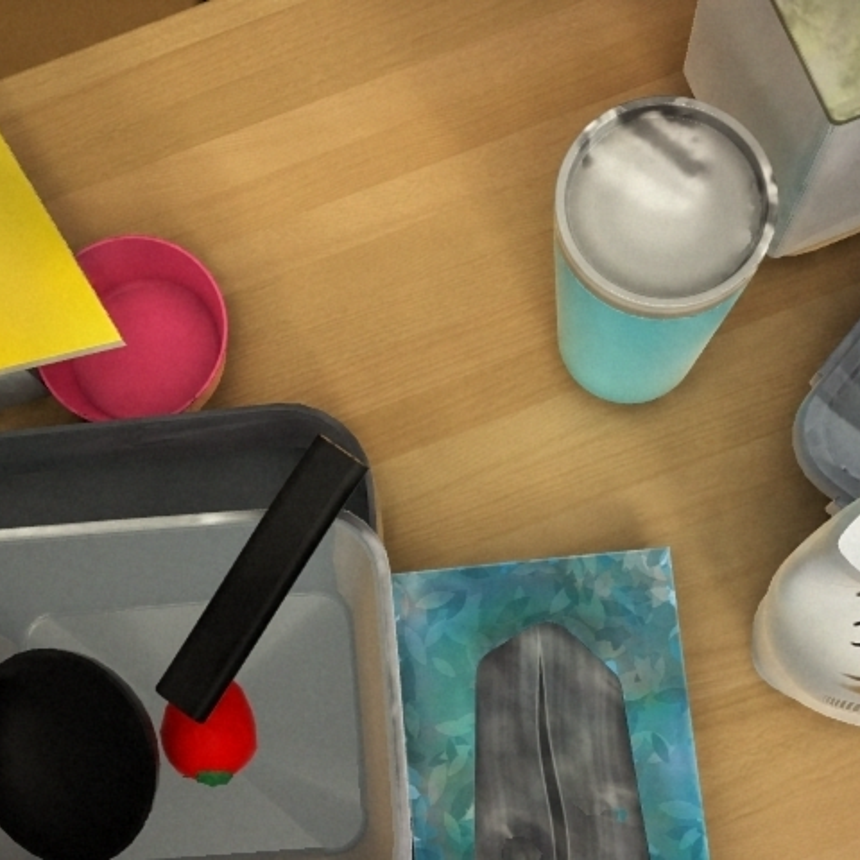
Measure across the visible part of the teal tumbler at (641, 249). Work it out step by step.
Real size ≈ 7.8 cm
Edges: (553, 249), (768, 249)
Apparent size = 768 − 553 = 215 px
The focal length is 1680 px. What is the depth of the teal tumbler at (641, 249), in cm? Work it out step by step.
Depth = focal length × real size / apparent size = 1680 × 7.8 / 215 = 60.9 cm
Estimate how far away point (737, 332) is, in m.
0.802
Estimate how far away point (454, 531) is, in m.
0.792
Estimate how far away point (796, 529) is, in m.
0.781
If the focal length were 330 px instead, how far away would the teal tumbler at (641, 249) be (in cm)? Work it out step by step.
Depth = focal length × real size / apparent size = 330 × 7.8 / 215 = 12.0 cm
